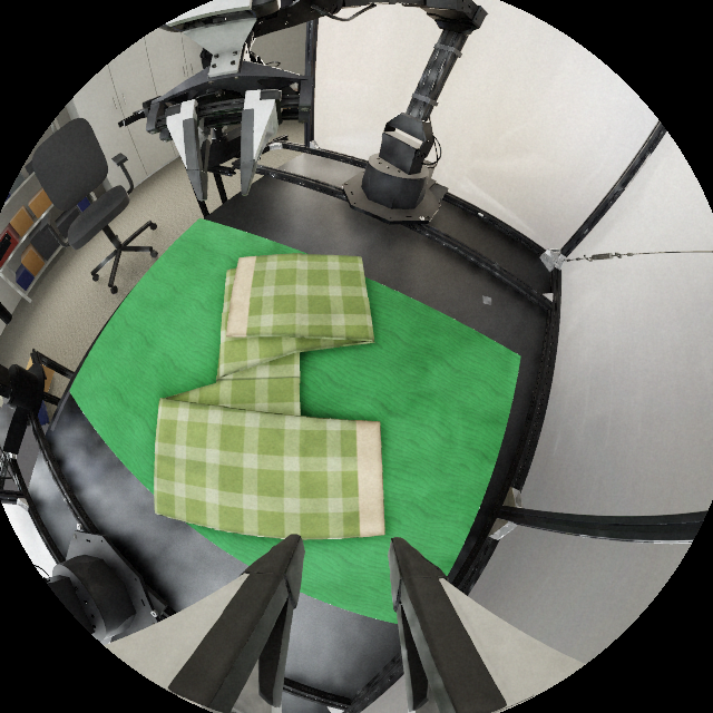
Find the distance between pixel (243,147) and the camera. -> Around 15.5 cm.
Depth comparison between the board @ (465,410) and the green plaid cloth @ (245,471): which is farther? -> The board.
When you look at this picture and think about how far things are from the camera, which would you say is nearer, pixel (419,221) or pixel (441,535)? -> Pixel (441,535).
What distance is pixel (416,289) from the camera at? -> Around 42.7 cm.
Checking: how far is pixel (523,330) from my camera right now? -> Around 42.0 cm.
How far off is pixel (471,497) from whoever took this picture? -> Around 23.7 cm.
